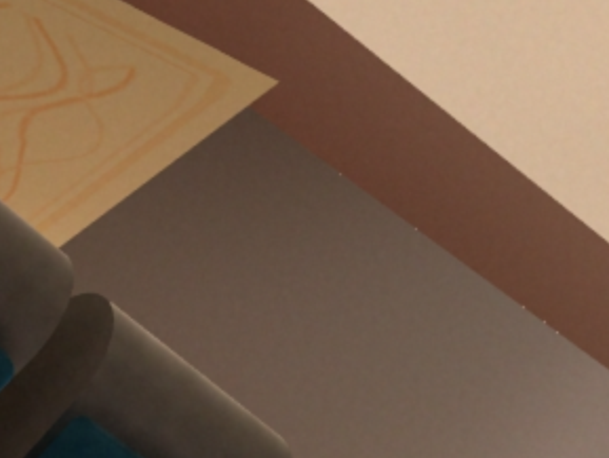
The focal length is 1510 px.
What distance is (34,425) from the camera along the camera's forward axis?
0.410 ft

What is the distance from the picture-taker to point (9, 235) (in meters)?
0.12

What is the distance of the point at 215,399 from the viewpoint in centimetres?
13.4

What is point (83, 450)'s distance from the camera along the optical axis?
0.12m

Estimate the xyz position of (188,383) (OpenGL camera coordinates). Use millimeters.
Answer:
(-10, -13, -132)

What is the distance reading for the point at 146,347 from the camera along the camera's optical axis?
0.424 ft

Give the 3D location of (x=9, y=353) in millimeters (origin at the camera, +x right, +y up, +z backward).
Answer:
(-23, -10, -117)

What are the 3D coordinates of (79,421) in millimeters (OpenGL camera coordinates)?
(-18, -16, -124)

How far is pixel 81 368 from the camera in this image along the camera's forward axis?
12.6 cm

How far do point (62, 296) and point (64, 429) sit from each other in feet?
0.04

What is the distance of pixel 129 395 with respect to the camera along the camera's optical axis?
0.13 meters

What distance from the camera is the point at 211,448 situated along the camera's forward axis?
5.19 inches

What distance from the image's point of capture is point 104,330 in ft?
0.42
